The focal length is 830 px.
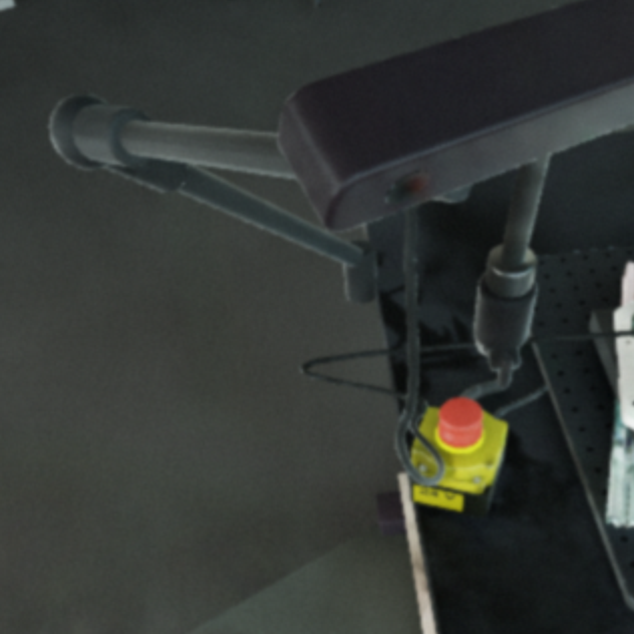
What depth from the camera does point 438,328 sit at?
890mm

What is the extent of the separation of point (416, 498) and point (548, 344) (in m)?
0.229

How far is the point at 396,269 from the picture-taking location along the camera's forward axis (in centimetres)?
97.1

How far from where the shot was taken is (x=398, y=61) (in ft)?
0.885

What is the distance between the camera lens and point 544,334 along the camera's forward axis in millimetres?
840

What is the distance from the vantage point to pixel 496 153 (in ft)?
0.919

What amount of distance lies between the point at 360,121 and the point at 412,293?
10.2 centimetres

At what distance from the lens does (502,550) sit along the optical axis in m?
0.669

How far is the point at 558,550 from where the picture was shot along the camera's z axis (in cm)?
66.3

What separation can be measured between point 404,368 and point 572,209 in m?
0.332

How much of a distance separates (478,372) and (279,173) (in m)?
0.486

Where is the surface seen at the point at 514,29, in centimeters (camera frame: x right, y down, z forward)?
(6.4, -8.8, 28.4)

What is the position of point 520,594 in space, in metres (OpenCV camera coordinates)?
(0.169, 0.225, 0.635)

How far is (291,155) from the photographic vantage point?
26.9 centimetres

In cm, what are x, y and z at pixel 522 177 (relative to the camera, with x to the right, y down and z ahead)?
(7.5, -4.8, 31.0)

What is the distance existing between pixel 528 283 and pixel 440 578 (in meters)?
0.380

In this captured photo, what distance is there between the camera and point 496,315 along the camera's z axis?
0.360 metres
